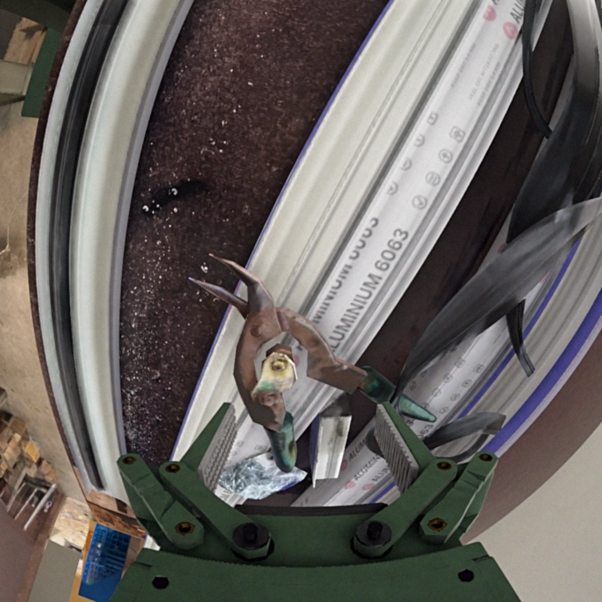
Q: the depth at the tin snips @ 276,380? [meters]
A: The tin snips @ 276,380 sits about 0.198 m away.
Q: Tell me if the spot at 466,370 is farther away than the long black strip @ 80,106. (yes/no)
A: yes
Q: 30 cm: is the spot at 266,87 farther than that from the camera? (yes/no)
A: no
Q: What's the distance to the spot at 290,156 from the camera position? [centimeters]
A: The camera is 21.8 cm from the spot at 290,156.
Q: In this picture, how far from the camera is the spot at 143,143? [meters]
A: Depth: 0.202 m.
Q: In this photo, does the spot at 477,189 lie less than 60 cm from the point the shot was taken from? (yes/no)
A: yes
